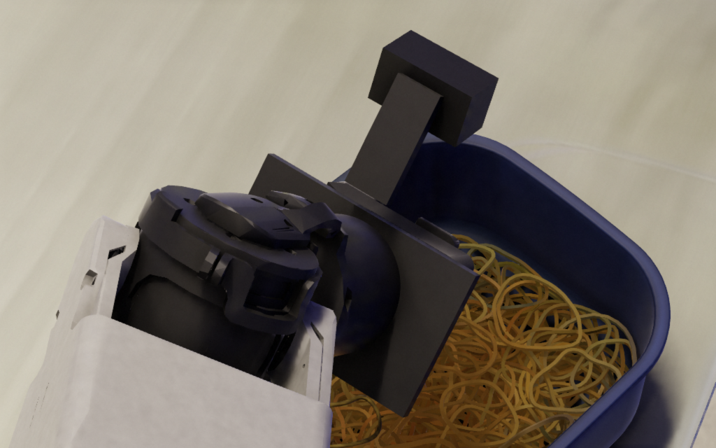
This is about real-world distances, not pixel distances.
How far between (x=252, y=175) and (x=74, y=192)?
8.8cm

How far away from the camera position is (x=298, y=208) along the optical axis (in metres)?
0.788

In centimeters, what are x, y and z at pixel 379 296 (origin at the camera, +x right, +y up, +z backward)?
(0.8, -2.8, -82.9)

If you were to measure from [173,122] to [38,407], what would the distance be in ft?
1.268

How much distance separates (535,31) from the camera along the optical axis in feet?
3.642

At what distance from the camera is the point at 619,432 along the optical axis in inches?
37.36

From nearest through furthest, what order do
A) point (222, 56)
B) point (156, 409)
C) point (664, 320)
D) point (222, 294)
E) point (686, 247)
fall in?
1. point (156, 409)
2. point (222, 294)
3. point (664, 320)
4. point (686, 247)
5. point (222, 56)

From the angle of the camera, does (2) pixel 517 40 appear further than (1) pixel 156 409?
Yes

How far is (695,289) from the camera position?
39.98 inches

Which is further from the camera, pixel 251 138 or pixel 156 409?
pixel 251 138

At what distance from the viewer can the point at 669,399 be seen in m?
0.979

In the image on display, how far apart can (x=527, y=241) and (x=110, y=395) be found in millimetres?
376

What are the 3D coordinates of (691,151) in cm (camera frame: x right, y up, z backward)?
(16.7, 3.6, -106.5)

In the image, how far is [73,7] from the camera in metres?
1.115

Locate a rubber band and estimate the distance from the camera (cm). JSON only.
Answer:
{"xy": [482, 444], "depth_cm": 93.4}

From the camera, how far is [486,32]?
110.9cm

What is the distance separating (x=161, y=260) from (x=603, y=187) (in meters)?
0.379

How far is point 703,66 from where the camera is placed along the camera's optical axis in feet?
3.601
